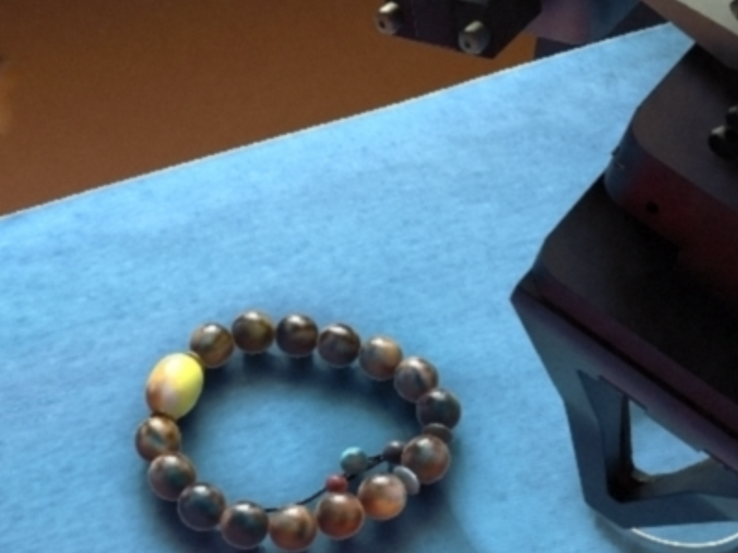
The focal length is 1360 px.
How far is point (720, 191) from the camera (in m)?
0.199
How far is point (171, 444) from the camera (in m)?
0.317
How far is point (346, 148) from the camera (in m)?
0.392
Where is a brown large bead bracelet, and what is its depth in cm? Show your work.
Position in the image: (389, 491)
Edge pixels: (146, 402), (445, 470)
Span in pixels = sqrt((445 - 146)^2 + (470 - 402)^2) = 307 px
Real span: about 7.3 cm
Depth = focal length * real span / span in pixels = 1360 * 7.3 / 307 = 32.3 cm
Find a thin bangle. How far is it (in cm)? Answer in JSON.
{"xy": [735, 542], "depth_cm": 31.6}
